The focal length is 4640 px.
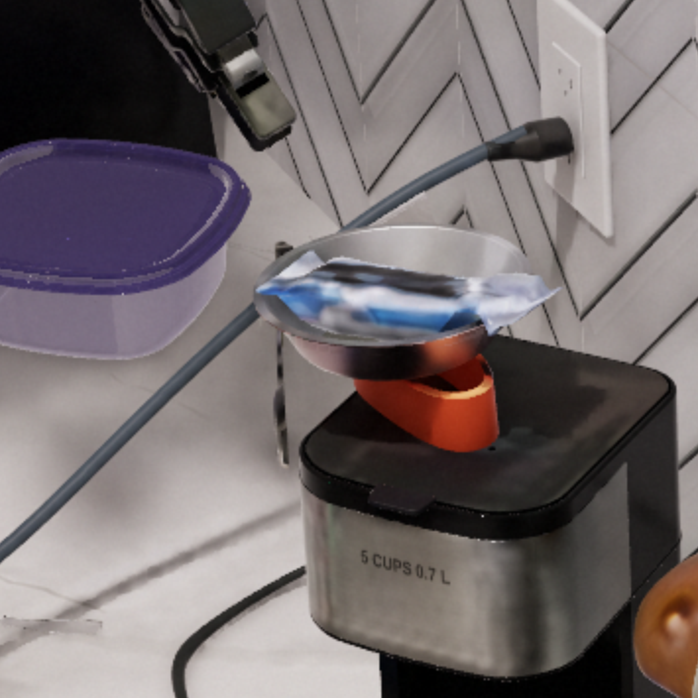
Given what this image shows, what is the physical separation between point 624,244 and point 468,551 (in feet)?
1.307

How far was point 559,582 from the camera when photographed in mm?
2111

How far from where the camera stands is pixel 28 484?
2.631 metres

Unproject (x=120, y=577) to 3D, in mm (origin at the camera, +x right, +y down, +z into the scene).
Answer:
(-125, 125, 2540)

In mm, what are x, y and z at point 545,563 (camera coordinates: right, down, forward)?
(89, 97, 2101)

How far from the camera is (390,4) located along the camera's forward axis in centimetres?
269.4

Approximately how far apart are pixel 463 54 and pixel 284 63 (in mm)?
307

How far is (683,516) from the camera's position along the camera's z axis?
2475 mm

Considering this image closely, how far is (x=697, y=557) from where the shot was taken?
6.847 ft

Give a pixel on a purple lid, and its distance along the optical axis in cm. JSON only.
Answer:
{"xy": [67, 199], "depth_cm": 279.5}

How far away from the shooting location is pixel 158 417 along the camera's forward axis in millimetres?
2687

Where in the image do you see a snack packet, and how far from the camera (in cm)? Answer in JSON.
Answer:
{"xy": [427, 301], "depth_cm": 211.5}

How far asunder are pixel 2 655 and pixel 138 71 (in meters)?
0.523

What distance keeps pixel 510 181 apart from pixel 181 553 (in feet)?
0.907

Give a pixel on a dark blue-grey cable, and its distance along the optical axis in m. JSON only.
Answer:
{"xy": [170, 388], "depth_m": 2.441}

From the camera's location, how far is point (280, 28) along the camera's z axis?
9.464ft

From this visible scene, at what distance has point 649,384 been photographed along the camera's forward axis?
218.7cm
